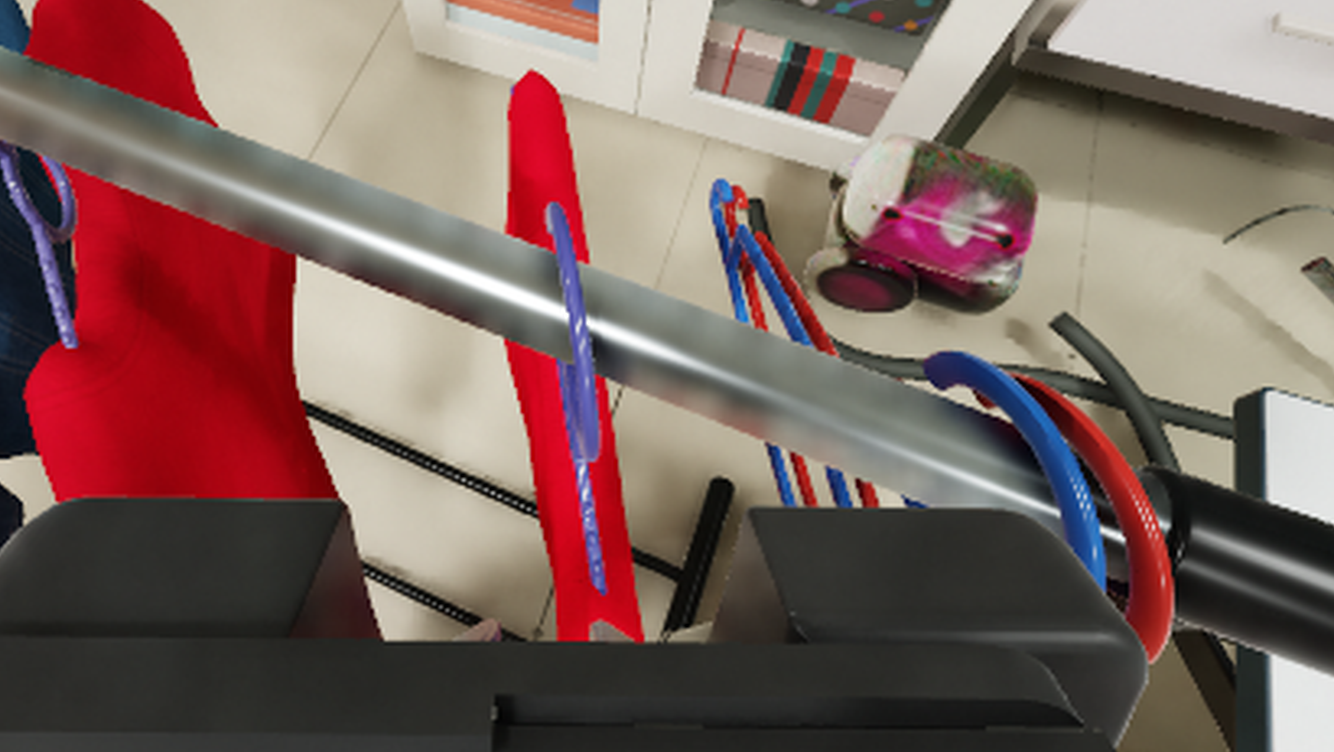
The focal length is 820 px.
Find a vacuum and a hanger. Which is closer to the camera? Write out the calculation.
Vacuum: at (893, 193), depth ≈ 102.3 cm
Hanger: at (1055, 463), depth ≈ 15.6 cm
Comparison: 15.6 < 102.3
Answer: hanger
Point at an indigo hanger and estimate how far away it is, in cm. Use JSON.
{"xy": [587, 421], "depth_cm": 17.6}
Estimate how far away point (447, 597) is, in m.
1.044
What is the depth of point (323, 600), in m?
0.048
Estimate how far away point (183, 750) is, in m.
0.037
